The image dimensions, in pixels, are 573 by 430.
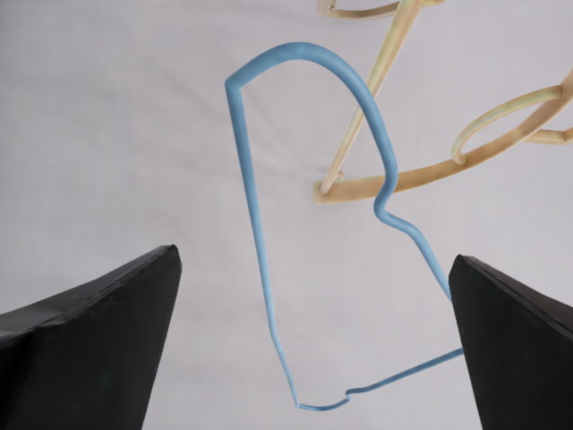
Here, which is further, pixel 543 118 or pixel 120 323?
pixel 543 118

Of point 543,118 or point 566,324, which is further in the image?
point 543,118

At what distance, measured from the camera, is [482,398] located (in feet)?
0.412

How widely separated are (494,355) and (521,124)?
0.210m

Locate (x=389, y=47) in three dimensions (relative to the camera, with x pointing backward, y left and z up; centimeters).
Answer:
(-20.0, -4.4, 7.0)

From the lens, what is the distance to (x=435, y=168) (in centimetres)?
38.9

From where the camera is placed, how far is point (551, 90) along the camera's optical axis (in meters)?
0.233

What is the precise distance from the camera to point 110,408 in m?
0.108

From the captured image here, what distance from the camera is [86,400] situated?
0.096 m

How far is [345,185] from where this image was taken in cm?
47.9

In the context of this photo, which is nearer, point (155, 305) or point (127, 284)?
point (127, 284)

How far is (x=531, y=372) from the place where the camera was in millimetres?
98

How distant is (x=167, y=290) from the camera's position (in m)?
0.144

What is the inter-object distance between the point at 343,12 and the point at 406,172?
194 mm

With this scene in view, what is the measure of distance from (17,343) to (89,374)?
0.023m

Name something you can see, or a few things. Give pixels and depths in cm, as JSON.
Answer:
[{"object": "blue wire hanger", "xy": [318, 52], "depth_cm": 11.6}, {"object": "thin wooden hanger", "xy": [321, 7], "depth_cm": 46.1}]

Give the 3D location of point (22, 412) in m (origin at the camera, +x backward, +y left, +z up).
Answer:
(-0.075, 0.042, -0.031)

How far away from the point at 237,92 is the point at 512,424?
10.5cm
